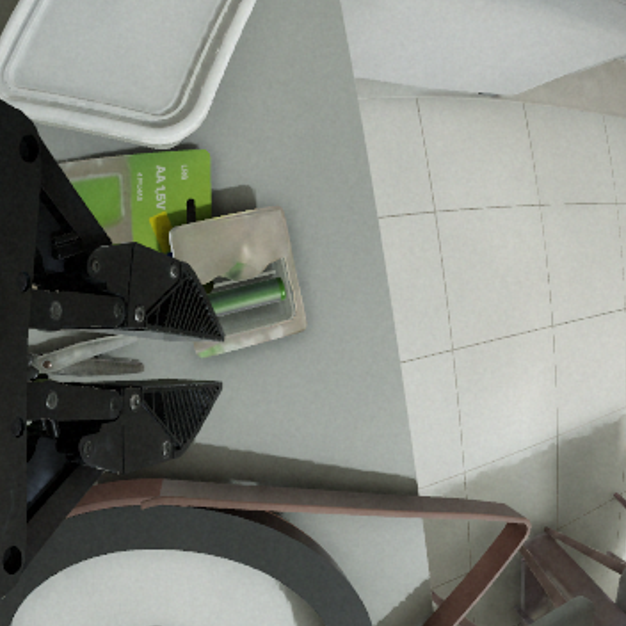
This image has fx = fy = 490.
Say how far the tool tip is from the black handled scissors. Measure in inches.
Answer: 4.1 inches.
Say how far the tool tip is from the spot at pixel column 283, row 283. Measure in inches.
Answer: 3.7 inches.
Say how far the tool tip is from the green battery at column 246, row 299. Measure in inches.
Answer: 3.2 inches.
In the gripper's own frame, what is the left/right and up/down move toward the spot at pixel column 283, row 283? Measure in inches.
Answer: Right: 0.7 inches, then up: 1.8 inches.
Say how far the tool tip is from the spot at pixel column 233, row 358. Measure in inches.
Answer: 3.6 inches.
